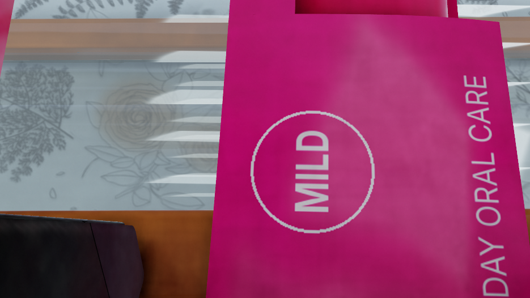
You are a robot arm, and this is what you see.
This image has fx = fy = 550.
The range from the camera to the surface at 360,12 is 78 mm.
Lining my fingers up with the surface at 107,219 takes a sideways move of 39 mm left.
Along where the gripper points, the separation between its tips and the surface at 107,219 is 8 mm.
